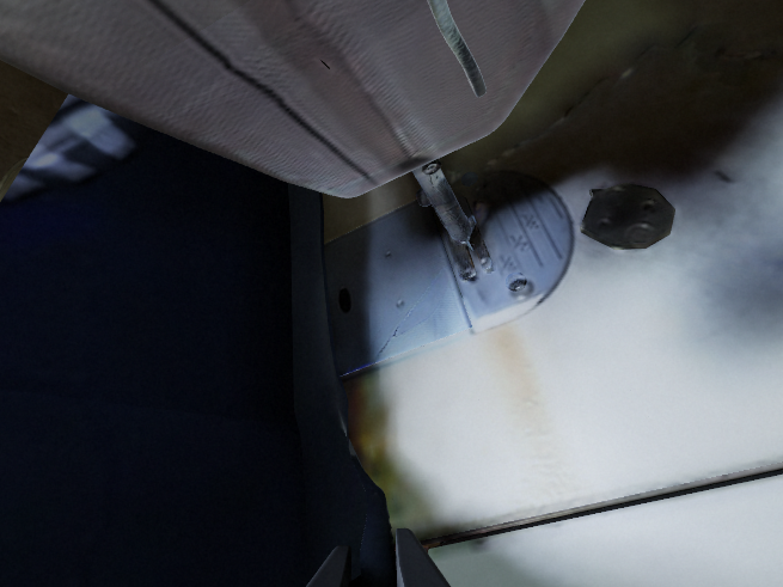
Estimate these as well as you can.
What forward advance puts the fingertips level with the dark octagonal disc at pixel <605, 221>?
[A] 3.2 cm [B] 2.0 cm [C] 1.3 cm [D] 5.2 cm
D
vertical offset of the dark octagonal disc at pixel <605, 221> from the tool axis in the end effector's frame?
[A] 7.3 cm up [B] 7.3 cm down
A
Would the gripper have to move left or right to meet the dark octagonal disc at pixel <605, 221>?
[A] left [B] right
B
